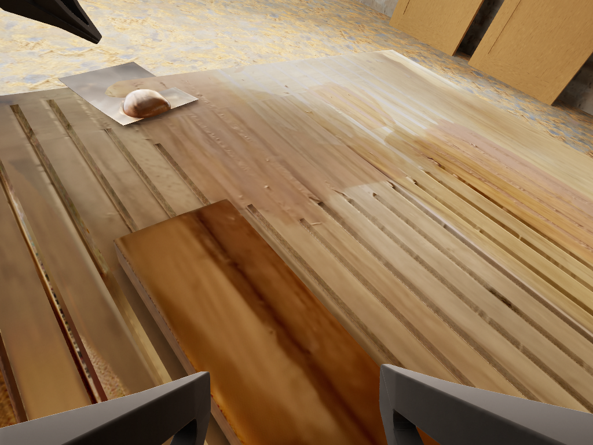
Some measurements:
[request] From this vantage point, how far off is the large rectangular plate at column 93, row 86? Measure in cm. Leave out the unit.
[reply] 38.0
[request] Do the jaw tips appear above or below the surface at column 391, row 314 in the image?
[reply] below
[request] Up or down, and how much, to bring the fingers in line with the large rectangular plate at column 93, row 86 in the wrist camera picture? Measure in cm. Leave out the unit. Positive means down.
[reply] -17.3
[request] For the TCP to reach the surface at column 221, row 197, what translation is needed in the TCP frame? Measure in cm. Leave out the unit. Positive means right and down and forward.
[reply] [-6.4, -5.4, +20.0]
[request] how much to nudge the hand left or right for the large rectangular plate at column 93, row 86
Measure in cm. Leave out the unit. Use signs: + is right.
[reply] -22.2
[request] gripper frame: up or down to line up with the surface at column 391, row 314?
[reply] down
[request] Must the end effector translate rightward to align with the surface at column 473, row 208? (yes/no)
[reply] yes
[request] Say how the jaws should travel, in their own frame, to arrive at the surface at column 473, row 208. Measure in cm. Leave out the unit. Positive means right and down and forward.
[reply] [+18.6, -4.1, +26.1]
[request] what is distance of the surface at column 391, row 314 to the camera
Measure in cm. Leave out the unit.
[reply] 25.0
